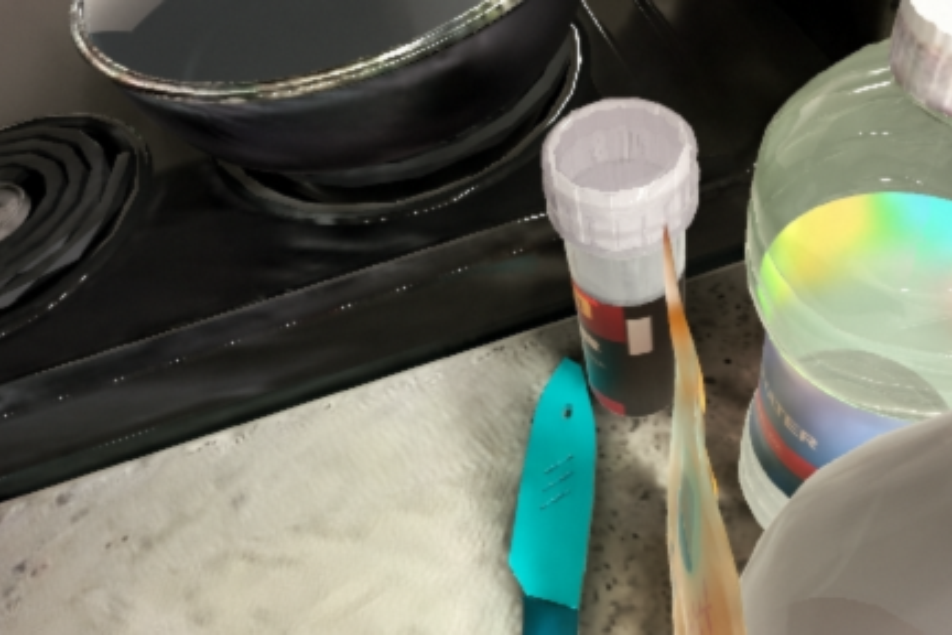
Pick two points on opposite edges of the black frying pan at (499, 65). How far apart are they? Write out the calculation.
True size ≈ 17.6 cm
Edge pixels: (178, 138), (550, 61)
Apparent size = sqrt((550 - 178)^2 + (138 - 61)^2) = 380 px
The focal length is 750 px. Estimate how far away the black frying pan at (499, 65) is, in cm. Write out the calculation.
Distance = focal length * true size / apparent size = 750 * 17.6 / 380 = 34.7 cm
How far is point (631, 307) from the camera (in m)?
0.266
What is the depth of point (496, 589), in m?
0.298
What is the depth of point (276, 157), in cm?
34.4
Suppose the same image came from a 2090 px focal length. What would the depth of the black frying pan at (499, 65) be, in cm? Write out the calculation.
Distance = focal length * true size / apparent size = 2090 * 17.6 / 380 = 96.8 cm
